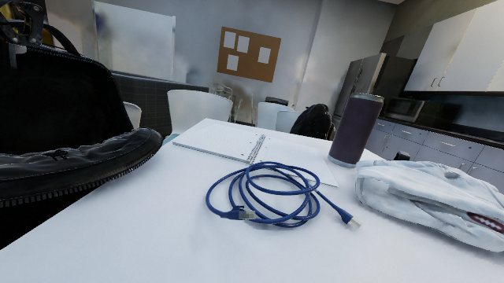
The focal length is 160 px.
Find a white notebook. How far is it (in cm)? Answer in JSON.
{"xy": [215, 145], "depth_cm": 44.5}
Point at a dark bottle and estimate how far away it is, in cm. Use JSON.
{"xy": [346, 154], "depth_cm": 47.2}
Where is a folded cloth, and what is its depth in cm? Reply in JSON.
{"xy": [479, 220], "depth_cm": 24.9}
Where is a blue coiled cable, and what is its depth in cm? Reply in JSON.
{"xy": [240, 212], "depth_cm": 17.0}
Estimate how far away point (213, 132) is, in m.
0.550
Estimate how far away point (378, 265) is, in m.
0.197
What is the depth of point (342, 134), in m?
0.473
